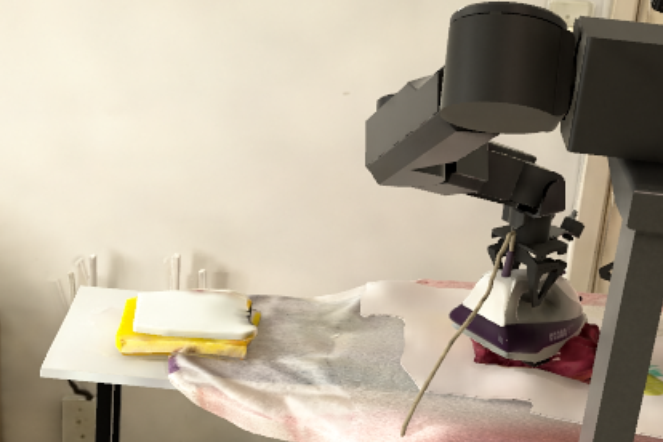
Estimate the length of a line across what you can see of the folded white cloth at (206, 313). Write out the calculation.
Physical size: about 17.6 cm
Opposite edges: (136, 309), (251, 316)
Size in the image = sqrt((251 - 136)^2 + (316 - 309)^2) = 115 px
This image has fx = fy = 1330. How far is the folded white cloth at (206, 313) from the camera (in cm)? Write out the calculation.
Depth = focal length * physical size / size in the image = 1330 * 17.6 / 115 = 203.5 cm
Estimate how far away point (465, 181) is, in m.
1.76
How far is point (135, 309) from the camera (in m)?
2.07
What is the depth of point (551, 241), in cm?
197.9
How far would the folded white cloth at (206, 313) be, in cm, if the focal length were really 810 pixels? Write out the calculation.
Depth = focal length * physical size / size in the image = 810 * 17.6 / 115 = 124.0 cm
